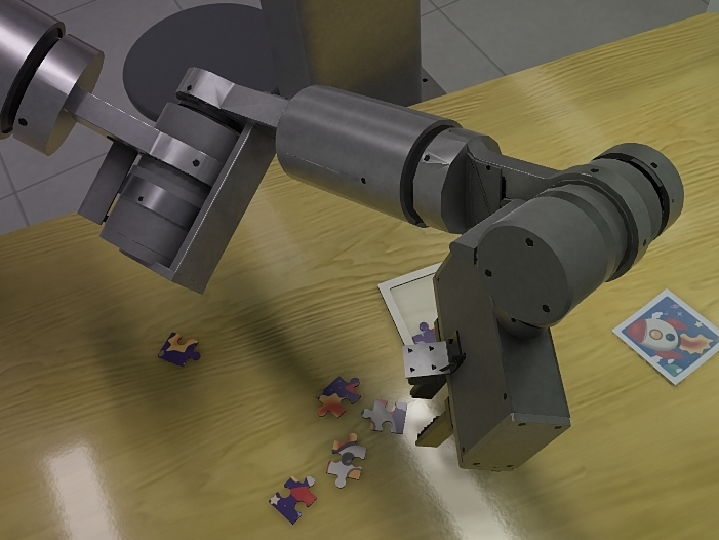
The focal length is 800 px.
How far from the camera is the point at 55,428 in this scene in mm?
754

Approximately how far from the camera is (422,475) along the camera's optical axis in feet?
2.296

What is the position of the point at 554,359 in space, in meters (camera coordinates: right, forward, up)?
(0.133, 0.543, -0.061)

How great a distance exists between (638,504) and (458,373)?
219 millimetres

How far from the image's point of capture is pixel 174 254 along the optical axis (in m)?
0.586

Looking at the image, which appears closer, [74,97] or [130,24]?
[74,97]

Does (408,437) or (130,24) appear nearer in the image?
(408,437)

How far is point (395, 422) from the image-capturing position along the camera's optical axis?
28.61 inches

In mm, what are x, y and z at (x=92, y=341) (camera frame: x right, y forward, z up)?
(-267, 804, -71)

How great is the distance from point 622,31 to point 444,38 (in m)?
0.463

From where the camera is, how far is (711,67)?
3.119 feet

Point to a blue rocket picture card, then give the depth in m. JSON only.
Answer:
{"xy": [676, 353], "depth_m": 0.744}

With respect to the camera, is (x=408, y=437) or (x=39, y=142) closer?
(x=39, y=142)

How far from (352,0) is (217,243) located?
0.394 meters

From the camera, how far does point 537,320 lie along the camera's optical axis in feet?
1.300

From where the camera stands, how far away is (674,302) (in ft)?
2.534

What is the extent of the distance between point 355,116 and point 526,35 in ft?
5.704

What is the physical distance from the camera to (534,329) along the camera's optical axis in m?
0.535
